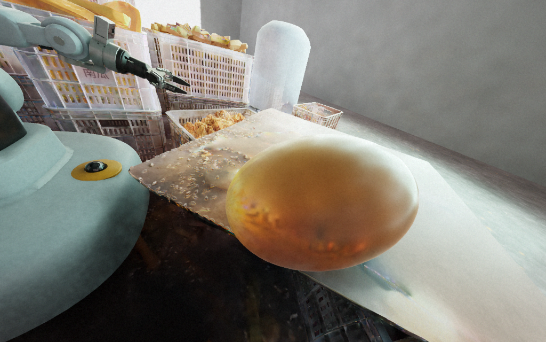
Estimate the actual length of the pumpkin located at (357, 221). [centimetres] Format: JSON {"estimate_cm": 27.4}
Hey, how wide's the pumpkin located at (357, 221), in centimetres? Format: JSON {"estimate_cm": 19.1}
